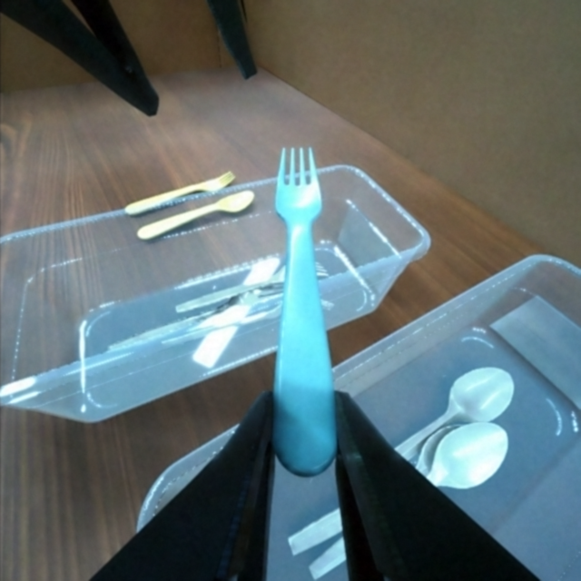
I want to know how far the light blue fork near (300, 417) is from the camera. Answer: 8.7 cm
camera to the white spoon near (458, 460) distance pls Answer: 20.4 cm
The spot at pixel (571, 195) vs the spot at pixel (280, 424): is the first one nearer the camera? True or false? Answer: false
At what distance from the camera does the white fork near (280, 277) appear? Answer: 29.1 cm
